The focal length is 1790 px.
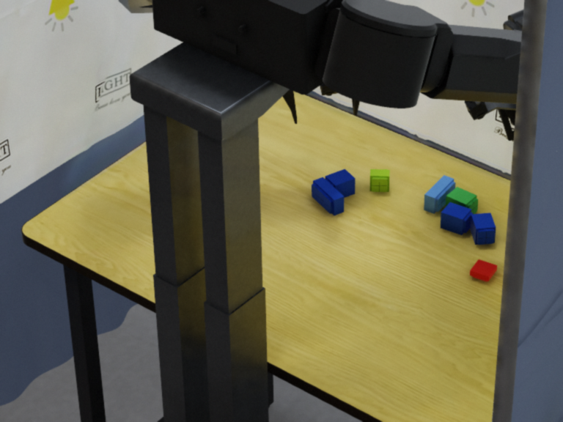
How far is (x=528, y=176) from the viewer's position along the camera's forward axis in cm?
183.3

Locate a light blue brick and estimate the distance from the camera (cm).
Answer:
(439, 190), 289.6 cm

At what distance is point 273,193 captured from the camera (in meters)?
2.952

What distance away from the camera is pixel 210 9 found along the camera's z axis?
2.263 meters

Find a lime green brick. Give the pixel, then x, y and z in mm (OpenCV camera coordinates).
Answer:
[383,180], at (166, -50, 2930)

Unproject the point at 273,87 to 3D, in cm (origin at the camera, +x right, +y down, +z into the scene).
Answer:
(-1.1, -15.6, 225.7)

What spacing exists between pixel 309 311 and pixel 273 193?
12.11 inches

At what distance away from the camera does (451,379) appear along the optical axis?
2581 mm

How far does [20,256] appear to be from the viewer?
3.037 metres

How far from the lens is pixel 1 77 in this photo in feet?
9.175

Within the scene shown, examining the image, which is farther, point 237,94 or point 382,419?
point 382,419

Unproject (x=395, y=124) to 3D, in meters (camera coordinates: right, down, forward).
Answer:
(0.196, -0.150, 3.081)

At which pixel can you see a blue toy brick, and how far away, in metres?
[321,193], 2.900 metres

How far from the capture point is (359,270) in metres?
2.785

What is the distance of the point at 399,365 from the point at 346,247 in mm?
287

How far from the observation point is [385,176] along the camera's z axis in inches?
115.39

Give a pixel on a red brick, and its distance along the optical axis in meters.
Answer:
(481, 274), 2.751 meters

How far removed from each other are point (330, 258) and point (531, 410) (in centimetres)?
70.7

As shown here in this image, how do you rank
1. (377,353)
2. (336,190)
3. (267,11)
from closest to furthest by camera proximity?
(267,11) → (377,353) → (336,190)

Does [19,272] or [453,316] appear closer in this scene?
[453,316]

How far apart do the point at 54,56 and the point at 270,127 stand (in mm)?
427
